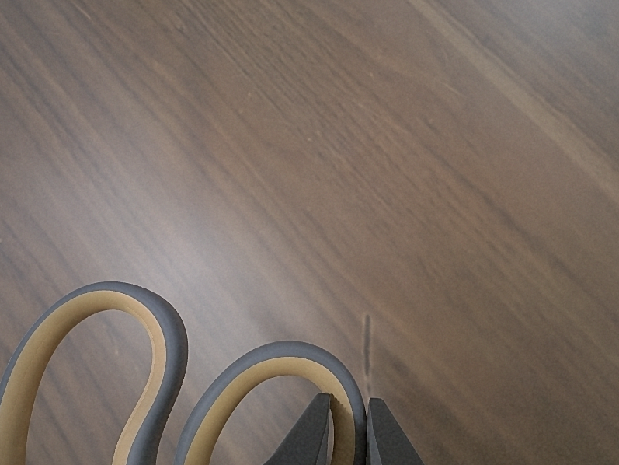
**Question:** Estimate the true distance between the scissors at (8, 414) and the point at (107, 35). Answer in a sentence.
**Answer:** The 3D distance between the scissors at (8, 414) and the point at (107, 35) comes to 6.8in.

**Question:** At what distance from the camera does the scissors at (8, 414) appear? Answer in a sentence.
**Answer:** The range from the camera to the scissors at (8, 414) is 4.2in.

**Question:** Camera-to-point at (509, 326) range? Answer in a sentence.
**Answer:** The range from the camera to the point at (509, 326) is 6.8in.

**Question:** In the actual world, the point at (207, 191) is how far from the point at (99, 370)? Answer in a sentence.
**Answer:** Taking depth into account, the point at (207, 191) and the point at (99, 370) are 3.2in apart.

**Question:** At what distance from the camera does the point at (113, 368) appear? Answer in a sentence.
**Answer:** The depth of the point at (113, 368) is 7.2in.

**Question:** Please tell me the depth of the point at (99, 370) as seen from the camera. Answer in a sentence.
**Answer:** From the lens, the point at (99, 370) is about 7.2in away.

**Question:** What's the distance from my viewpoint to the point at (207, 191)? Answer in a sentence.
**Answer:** In this image, the depth of the point at (207, 191) is roughly 7.7in.

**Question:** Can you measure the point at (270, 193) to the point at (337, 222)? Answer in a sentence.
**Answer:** The 3D distance between the point at (270, 193) and the point at (337, 222) comes to 1.2in.

